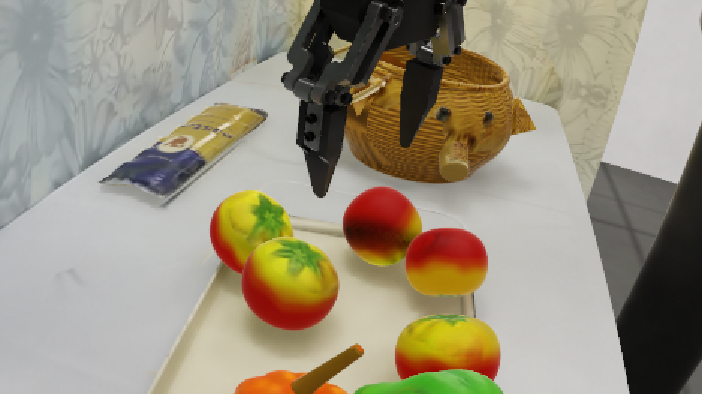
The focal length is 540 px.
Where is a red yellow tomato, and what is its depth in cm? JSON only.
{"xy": [386, 219], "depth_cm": 45.2}
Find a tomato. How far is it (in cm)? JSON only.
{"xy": [458, 258], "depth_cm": 41.8}
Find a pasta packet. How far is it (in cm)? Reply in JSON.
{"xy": [192, 141], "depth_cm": 62.9}
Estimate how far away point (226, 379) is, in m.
0.358
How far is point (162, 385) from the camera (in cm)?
33.8
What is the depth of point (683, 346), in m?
0.543
